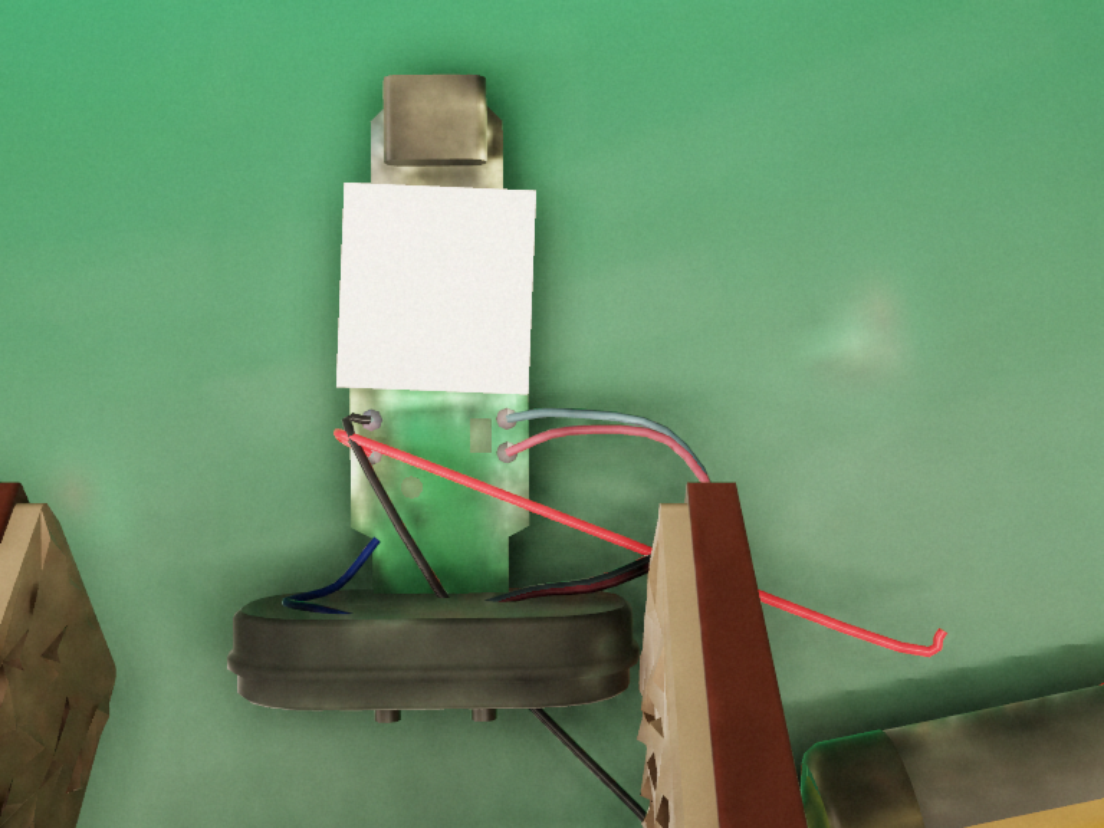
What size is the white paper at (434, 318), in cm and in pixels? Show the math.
Actual size ≈ 1.8 cm
Edge pixels: (432, 390), (440, 187)
Size in pixels = √((440 - 432)² + (390 - 187)²) = 203 px
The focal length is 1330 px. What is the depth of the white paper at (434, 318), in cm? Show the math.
Depth = focal length × actual size / size in pixels = 1330 × 1.8 / 203 = 11.8 cm
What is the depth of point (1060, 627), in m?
0.123
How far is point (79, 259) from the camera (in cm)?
12.2
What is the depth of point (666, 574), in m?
0.090
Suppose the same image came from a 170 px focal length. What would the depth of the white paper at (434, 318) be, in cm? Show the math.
Depth = focal length × actual size / size in pixels = 170 × 1.8 / 203 = 1.5 cm
